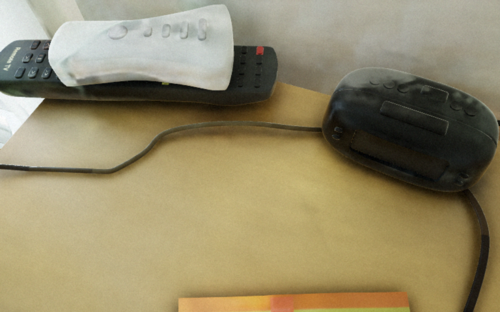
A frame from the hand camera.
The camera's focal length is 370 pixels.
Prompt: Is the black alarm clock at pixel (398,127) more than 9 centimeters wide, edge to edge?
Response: No

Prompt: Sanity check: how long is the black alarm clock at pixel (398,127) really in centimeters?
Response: About 10.1 centimeters, I think.

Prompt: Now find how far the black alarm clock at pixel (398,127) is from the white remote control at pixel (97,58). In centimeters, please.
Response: The distance is about 19.8 centimeters.

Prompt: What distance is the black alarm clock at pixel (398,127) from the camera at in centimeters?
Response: Roughly 22.3 centimeters.

